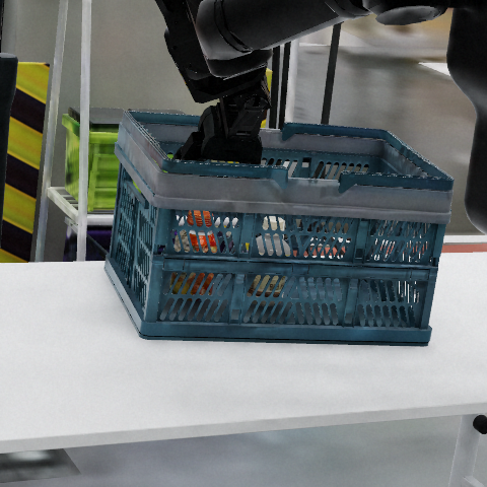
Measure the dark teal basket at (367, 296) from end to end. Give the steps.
Actual size ≈ 50.0 cm
Edge pixels: (112, 223), (442, 246)
Size in pixels = √((442 − 112)² + (246 − 223)²) = 331 px
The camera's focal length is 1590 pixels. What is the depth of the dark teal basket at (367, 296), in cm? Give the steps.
Distance = focal length × actual size / size in pixels = 1590 × 50.0 / 331 = 240.2 cm
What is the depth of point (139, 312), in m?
2.220
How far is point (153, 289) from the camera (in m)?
2.176
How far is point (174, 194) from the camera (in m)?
2.140
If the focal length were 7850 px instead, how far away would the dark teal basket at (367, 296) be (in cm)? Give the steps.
Distance = focal length × actual size / size in pixels = 7850 × 50.0 / 331 = 1185.8 cm
